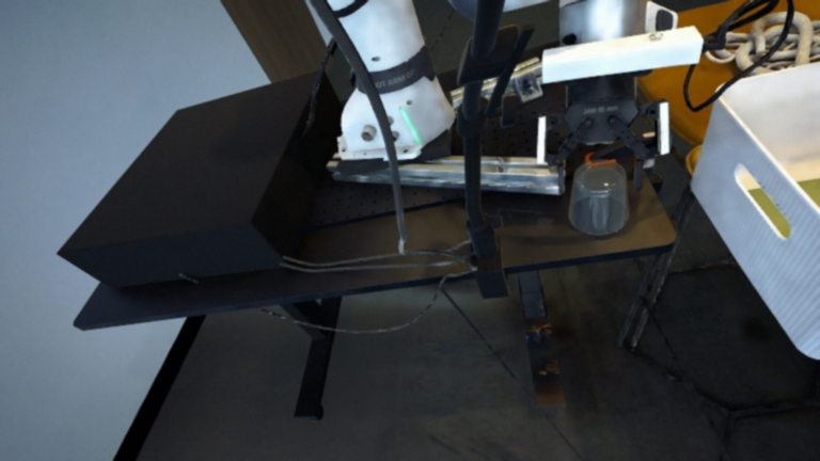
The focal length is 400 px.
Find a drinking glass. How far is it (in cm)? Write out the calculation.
Position in the image: (595, 187)
Opposite edges: (598, 160), (598, 235)
Span in the image = 235 - 160 = 75 px
Actual span ~ 10.1 cm
Distance from the camera = focal length * actual span / span in the image = 400 * 10.1 / 75 = 53.9 cm
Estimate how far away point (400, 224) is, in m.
0.248
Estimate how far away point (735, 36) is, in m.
0.762
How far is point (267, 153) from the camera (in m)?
0.731
